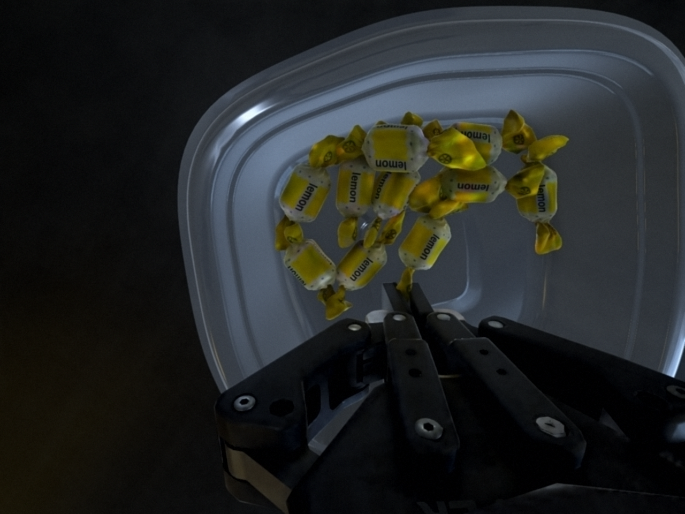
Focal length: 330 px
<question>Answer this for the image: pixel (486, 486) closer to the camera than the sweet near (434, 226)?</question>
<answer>yes</answer>
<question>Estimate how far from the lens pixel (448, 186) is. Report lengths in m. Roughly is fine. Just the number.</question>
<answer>0.14</answer>
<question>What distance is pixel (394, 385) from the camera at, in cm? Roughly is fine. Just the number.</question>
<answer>8</answer>
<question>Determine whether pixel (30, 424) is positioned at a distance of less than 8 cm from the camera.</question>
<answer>no</answer>
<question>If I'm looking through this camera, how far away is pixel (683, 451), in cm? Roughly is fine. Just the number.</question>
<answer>8</answer>
